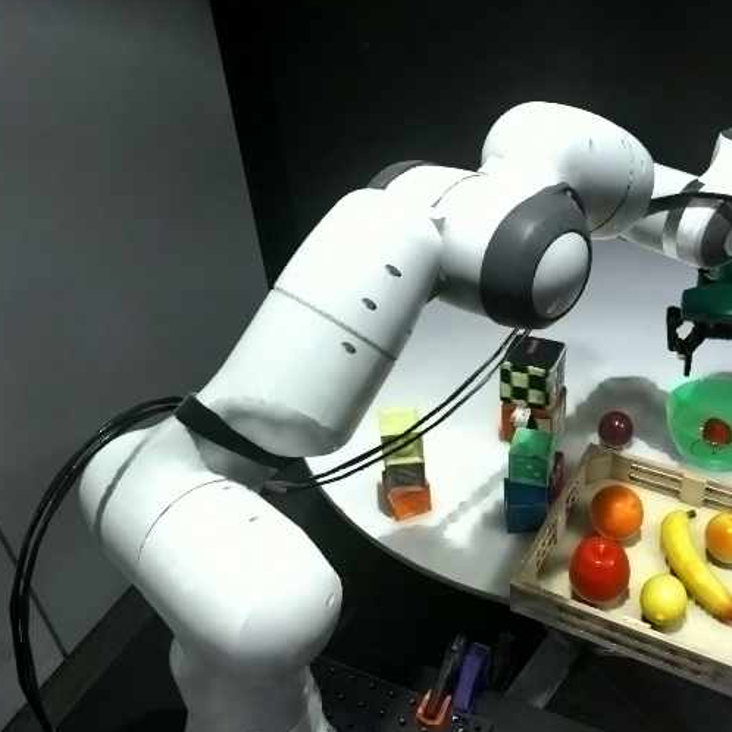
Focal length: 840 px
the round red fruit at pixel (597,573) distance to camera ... 99 centimeters
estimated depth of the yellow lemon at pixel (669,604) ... 96 centimeters
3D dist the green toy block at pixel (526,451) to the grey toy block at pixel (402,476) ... 17 centimeters
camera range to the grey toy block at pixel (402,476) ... 113 centimeters
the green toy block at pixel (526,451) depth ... 111 centimeters
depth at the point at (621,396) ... 135 centimeters
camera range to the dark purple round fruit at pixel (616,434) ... 122 centimeters
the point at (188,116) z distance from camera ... 195 centimeters
